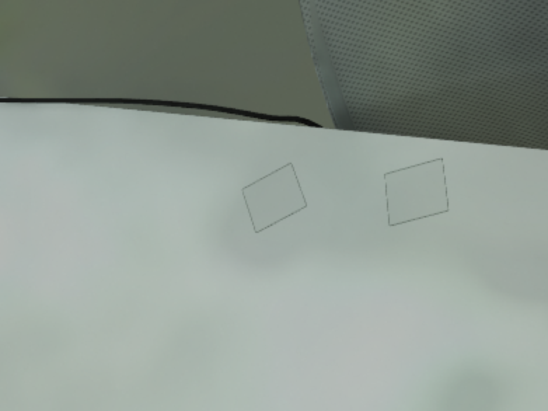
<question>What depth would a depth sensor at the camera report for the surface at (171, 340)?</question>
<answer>Roughly 92.9 centimetres.</answer>
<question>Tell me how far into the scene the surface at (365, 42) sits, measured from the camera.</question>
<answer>Roughly 92.6 centimetres.</answer>
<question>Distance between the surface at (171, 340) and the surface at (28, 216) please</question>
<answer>Roughly 23.7 centimetres.</answer>
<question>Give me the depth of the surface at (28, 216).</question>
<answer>Roughly 107.9 centimetres.</answer>
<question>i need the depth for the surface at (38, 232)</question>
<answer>Roughly 106.3 centimetres.</answer>
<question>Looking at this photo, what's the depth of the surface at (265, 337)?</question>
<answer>Roughly 88.7 centimetres.</answer>
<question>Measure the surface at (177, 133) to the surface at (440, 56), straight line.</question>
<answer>Roughly 26.1 centimetres.</answer>
